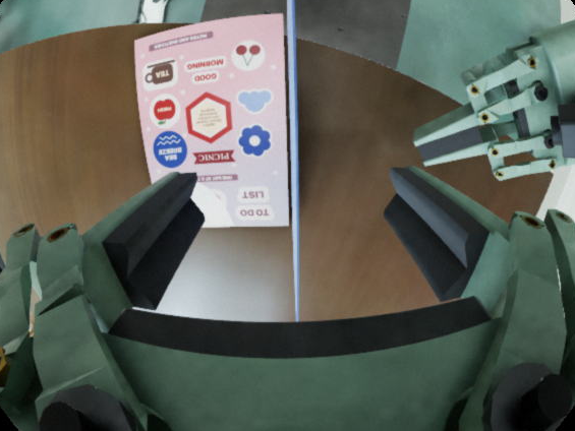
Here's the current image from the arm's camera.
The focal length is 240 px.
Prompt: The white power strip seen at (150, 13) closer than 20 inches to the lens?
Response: No

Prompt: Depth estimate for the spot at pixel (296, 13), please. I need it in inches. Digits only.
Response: 17.6

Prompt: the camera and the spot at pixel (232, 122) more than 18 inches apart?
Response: No

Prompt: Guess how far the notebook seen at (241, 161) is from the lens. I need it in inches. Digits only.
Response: 9.0

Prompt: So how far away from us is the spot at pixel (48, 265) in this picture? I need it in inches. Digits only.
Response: 1.0

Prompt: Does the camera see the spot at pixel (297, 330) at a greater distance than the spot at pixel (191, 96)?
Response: No

